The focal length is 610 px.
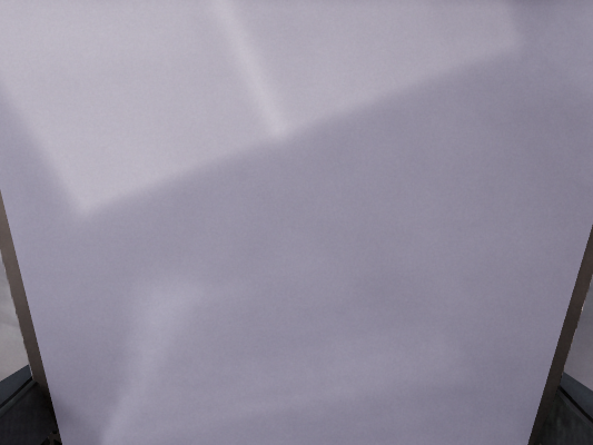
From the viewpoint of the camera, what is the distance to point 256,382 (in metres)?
0.086

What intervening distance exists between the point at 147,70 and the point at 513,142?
4.1 centimetres

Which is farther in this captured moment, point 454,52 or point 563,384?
point 563,384

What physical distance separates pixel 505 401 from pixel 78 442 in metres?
0.063

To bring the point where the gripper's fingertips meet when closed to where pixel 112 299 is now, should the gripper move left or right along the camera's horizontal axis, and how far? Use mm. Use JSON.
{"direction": "left", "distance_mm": 23}

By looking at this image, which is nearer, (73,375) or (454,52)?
(454,52)

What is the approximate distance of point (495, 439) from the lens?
9.1 cm

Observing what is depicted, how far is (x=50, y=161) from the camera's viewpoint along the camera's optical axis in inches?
2.74

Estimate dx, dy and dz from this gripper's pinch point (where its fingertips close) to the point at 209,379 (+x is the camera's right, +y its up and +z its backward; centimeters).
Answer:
(-1.2, 0.6, 1.4)

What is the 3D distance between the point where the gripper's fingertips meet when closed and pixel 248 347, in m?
0.021

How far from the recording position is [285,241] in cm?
7.5

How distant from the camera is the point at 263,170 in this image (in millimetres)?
70

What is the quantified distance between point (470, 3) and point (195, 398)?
0.063 m

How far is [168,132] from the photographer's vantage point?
0.068 meters

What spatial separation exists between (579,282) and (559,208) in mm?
12

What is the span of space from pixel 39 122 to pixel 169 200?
0.65 inches

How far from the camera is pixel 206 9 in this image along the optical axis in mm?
61

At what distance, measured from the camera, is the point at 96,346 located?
0.083 m

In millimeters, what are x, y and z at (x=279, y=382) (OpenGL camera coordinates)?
(-2, -22, -86)

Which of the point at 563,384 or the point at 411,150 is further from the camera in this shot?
the point at 563,384

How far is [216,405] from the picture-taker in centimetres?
8.8

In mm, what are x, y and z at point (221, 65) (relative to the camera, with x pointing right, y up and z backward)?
(-8, 16, -64)

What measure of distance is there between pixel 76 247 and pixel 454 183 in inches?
1.82

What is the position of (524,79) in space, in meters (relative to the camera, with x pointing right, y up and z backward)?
(0.024, 0.015, -0.065)
